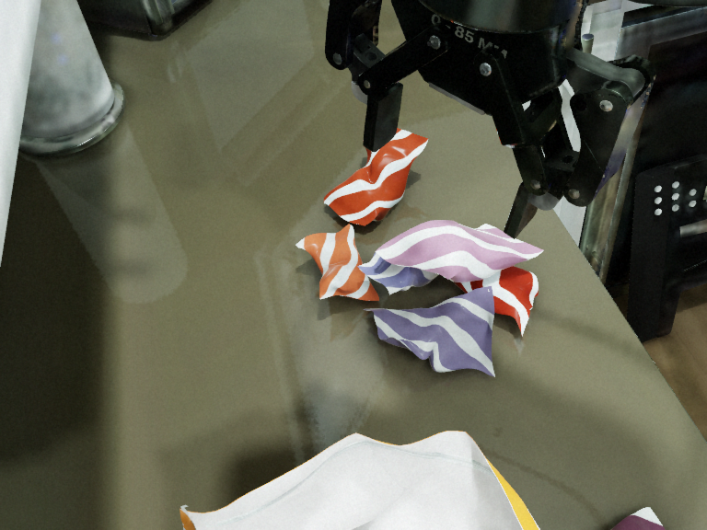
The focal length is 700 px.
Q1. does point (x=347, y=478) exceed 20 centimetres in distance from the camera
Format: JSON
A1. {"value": true}

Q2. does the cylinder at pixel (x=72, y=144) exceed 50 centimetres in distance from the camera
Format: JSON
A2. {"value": true}

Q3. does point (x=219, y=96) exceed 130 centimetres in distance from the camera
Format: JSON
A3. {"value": false}

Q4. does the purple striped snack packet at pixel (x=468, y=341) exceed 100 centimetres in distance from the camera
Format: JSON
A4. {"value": false}

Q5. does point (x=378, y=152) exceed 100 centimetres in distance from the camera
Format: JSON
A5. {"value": false}

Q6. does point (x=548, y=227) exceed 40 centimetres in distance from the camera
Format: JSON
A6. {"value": true}

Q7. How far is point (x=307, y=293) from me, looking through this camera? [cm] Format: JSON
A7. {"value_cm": 66.4}

